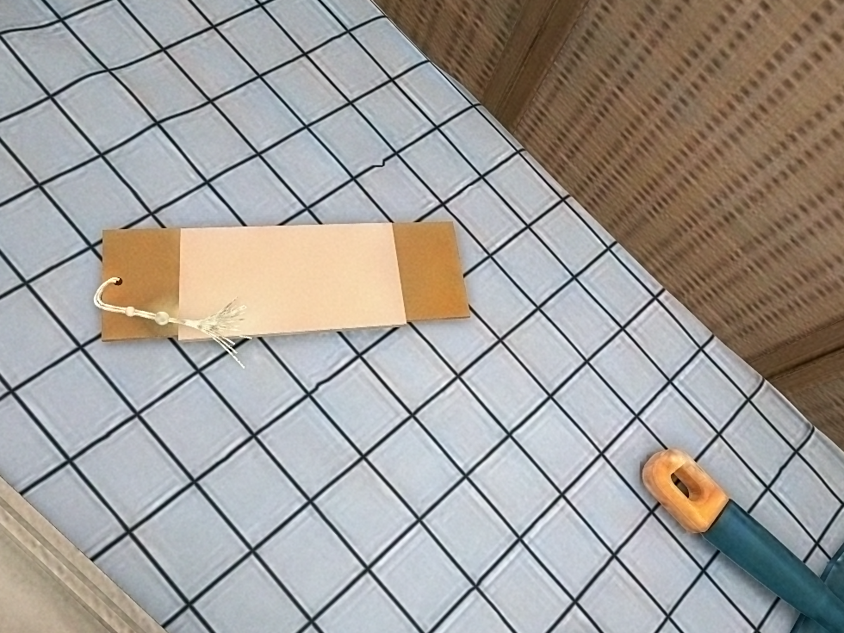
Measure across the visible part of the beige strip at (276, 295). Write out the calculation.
Real size ≈ 21.2 cm
Endpoints: (94, 300), (465, 291)
Apparent size = √((465 - 94)² + (300 - 291)²) = 371 px
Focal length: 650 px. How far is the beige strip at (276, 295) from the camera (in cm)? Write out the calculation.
Distance from the camera = focal length × real size / apparent size = 650 × 21.2 / 371 = 37.1 cm
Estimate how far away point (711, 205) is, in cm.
72.9
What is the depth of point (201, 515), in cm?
33.7
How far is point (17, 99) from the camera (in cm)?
38.1
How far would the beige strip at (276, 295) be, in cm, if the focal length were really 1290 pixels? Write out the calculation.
Distance from the camera = focal length × real size / apparent size = 1290 × 21.2 / 371 = 73.7 cm
